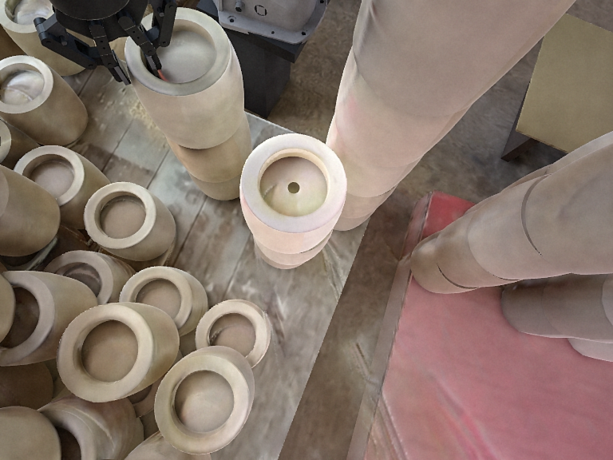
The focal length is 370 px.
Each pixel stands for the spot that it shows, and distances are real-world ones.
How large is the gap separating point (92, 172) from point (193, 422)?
1.607 ft

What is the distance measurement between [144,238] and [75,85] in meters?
0.462

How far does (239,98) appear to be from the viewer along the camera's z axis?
513 millimetres

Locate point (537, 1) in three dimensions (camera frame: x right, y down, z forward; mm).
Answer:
(125, -124, 203)

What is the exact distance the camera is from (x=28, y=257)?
67.1 centimetres

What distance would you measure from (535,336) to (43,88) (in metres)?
1.132

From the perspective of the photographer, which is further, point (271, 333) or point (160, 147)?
point (160, 147)

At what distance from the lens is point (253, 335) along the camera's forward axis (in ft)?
2.202

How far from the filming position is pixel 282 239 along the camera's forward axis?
0.452m

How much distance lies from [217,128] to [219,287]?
388mm

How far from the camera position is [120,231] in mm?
692

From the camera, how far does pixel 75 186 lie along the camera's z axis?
678 millimetres

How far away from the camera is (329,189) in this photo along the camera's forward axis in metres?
0.450

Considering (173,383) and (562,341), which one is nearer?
(173,383)

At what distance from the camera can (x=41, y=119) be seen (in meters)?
0.725

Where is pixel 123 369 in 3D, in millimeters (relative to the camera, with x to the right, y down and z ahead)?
(-255, 194, 522)

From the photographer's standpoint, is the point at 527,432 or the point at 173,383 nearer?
the point at 173,383

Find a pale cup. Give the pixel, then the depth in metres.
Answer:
(274, 208), 0.454 metres
